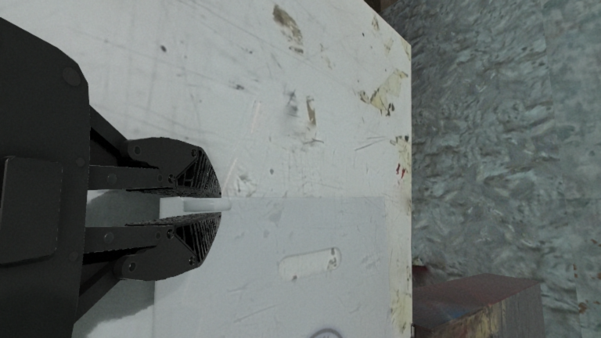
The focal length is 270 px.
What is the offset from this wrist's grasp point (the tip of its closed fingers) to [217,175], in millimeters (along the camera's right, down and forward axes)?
(-2, -21, 13)

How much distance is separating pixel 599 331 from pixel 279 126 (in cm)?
104.8

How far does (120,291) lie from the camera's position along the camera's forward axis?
0.164m

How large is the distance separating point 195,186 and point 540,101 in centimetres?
117.0

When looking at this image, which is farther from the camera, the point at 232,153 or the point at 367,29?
the point at 367,29

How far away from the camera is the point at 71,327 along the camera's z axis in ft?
0.216

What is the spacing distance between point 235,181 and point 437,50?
1.322 metres

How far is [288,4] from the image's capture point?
0.927 ft

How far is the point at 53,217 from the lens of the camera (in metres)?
0.061

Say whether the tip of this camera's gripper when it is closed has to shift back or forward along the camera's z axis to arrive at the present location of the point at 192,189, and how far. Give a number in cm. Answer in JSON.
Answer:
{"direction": "back", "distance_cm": 5.4}

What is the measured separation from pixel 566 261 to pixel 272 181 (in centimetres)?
100.2

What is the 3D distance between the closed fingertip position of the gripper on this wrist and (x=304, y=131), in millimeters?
123

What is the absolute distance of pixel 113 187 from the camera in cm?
9.6

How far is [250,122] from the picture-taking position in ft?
0.776

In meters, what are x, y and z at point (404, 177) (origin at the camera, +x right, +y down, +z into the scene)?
(0.154, 0.012, 0.400)

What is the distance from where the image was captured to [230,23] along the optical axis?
0.234 metres

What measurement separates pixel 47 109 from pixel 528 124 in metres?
1.202

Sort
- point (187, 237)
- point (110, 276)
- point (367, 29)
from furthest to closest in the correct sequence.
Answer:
point (367, 29), point (187, 237), point (110, 276)

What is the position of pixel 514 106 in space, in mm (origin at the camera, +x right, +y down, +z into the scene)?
(761, -224, 955)

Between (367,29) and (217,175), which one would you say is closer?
(217,175)

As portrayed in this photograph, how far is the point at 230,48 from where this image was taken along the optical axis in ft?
0.760

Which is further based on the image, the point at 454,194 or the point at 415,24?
the point at 415,24

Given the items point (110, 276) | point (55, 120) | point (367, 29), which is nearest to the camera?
point (55, 120)

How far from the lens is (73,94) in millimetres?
69

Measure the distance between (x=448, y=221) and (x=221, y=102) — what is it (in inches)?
42.46

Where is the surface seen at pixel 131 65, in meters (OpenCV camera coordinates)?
(-0.114, -0.070, 0.181)

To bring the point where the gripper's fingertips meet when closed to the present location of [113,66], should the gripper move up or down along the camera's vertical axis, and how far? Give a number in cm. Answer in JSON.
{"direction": "up", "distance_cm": 9.3}
